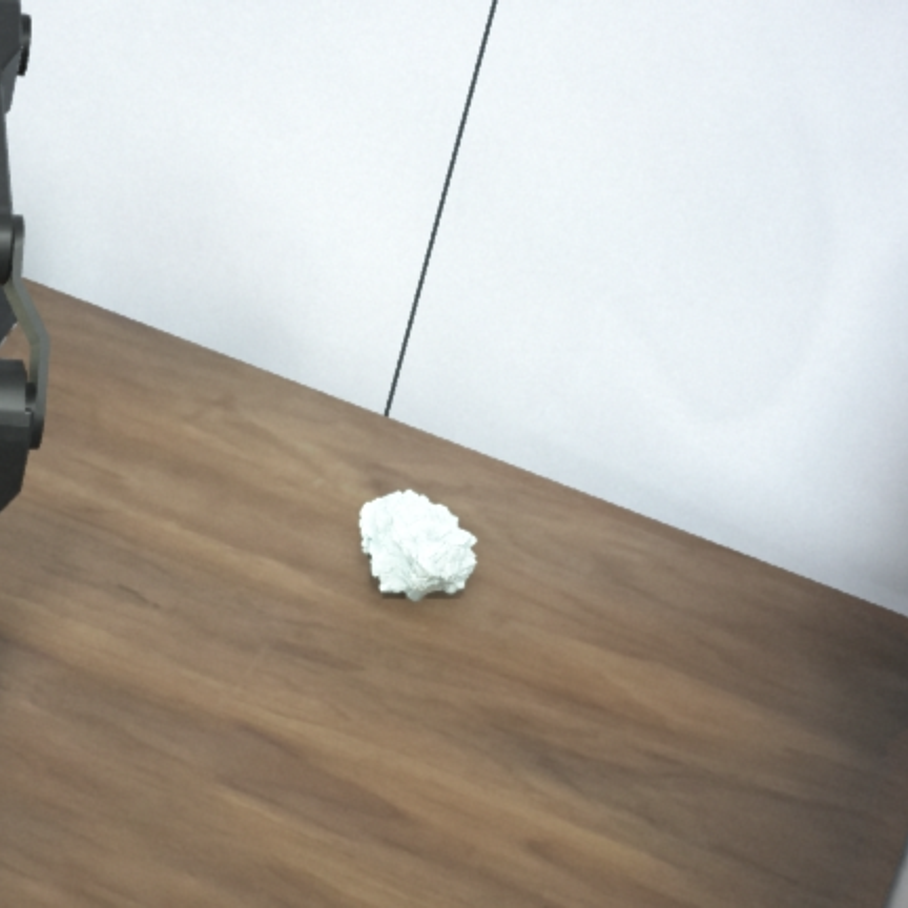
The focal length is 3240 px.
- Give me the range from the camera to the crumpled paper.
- approximately 2.12 m
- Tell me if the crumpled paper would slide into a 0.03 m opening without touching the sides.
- no
